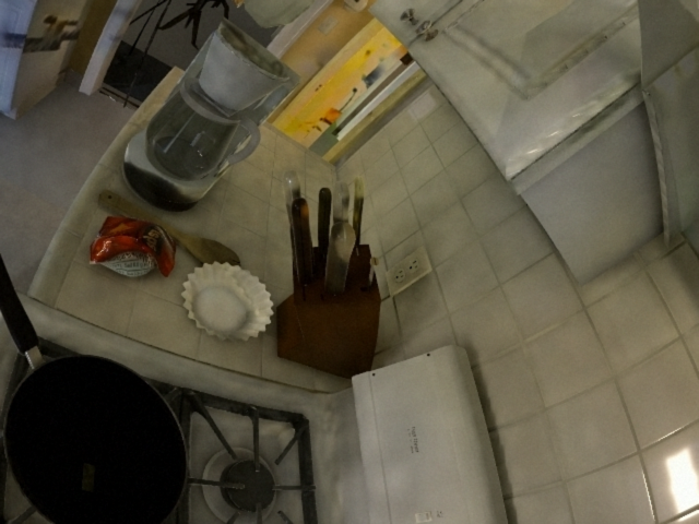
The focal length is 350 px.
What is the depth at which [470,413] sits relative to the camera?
41.6 centimetres

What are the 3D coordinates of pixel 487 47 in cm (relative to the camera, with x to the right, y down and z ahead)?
(16.9, -26.3, 34.6)

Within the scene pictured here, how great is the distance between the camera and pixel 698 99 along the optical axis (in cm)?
18.3

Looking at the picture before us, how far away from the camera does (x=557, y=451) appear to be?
369mm

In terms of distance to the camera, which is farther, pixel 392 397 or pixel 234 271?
pixel 234 271

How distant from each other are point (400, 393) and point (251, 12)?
69.3 centimetres

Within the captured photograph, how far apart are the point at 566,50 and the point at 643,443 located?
0.465 m

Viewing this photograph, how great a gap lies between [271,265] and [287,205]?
0.283 metres

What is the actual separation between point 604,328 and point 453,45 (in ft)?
1.459

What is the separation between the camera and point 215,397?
0.454 metres

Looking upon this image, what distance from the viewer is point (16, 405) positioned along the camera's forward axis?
20.1cm

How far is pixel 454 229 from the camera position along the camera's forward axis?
674mm

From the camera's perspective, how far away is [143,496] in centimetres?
28.1

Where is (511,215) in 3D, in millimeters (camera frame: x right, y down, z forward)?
(295, -84, 582)

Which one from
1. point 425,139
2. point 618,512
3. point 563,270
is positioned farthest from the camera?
point 425,139

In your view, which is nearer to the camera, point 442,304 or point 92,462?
point 92,462

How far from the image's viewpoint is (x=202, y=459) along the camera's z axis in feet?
1.362
